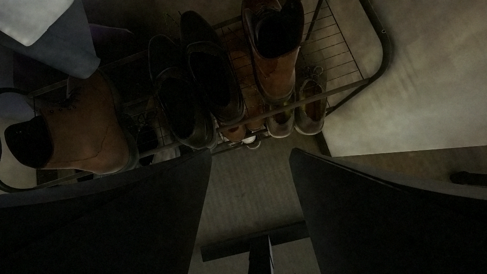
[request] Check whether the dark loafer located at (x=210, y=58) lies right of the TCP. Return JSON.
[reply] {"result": false}
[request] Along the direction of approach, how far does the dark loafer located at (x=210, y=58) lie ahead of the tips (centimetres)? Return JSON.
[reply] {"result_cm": 36.8}
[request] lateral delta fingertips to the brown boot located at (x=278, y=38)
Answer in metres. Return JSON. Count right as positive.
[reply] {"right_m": 0.077}
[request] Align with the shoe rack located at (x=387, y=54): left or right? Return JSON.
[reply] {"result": "right"}
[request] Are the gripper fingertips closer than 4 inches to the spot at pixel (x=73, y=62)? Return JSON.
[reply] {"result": false}
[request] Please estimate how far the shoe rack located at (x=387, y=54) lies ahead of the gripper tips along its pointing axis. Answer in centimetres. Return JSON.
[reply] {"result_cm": 28.4}
